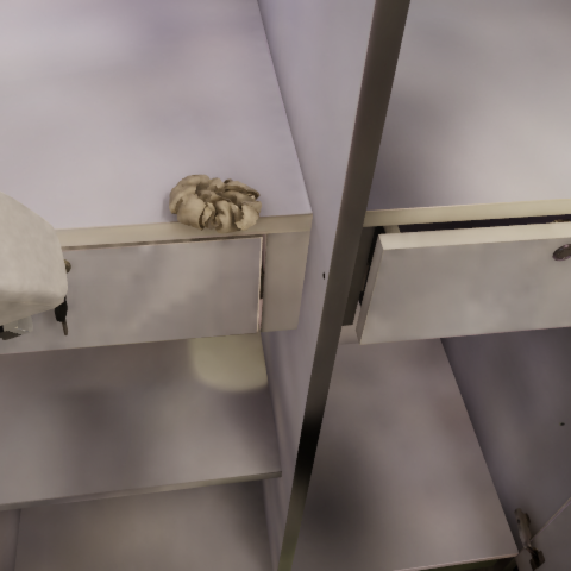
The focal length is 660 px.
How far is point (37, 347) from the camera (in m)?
0.753
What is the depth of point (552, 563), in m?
1.247
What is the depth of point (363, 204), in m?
0.543
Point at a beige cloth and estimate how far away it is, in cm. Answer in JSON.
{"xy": [227, 200], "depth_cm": 62.3}
